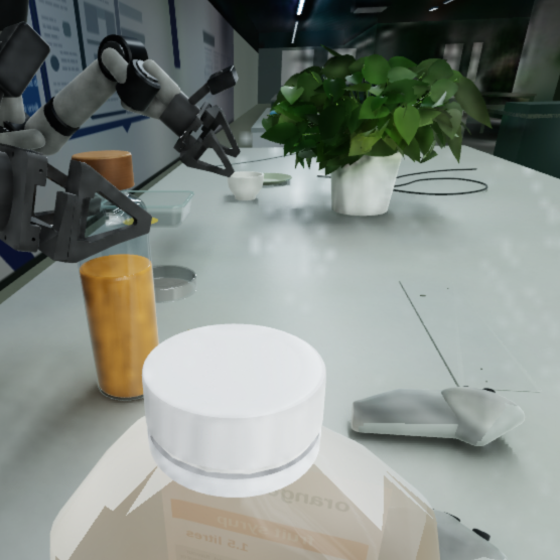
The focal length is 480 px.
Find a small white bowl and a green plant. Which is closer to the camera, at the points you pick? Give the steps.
Small white bowl: at (240, 188), depth ≈ 123.8 cm
Green plant: at (369, 135), depth ≈ 92.6 cm
Compare the depths: 92.6 < 123.8
Closer to the camera: green plant
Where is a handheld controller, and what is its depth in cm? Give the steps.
Pixel: (486, 411)
Edge pixels: (435, 436), (440, 389)
Size in the image = √((440 - 435)² + (436 - 389)²) = 47 px
Real size ≈ 4.0 cm
Distance = focal length × real size / size in the image = 480 × 4.0 / 47 = 40.9 cm
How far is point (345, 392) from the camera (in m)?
0.48
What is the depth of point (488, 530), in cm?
32.8
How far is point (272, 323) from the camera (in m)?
0.62
